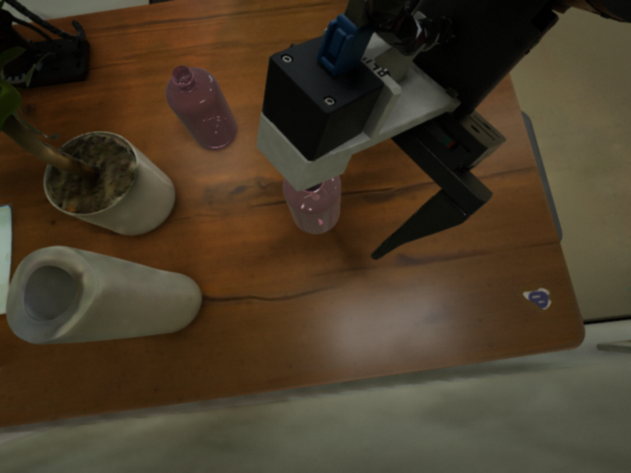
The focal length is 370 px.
What's farther from the viewpoint: the pink bottle at pixel (x=199, y=98) or point (x=200, y=191)?
Answer:
point (x=200, y=191)
What's farther from the viewpoint: the white cylinder at pixel (x=62, y=275) or point (x=385, y=57)?
Answer:
the white cylinder at pixel (x=62, y=275)
What's farther from the viewpoint: the potted plant at pixel (x=138, y=203) or point (x=586, y=219)?
Answer:
point (x=586, y=219)
What's farther from the viewpoint: point (x=467, y=107) or point (x=485, y=356)?
Answer:
point (x=485, y=356)
Guess how far point (x=436, y=218) is from the lens. (Unit: metres)
Answer:
0.192 metres
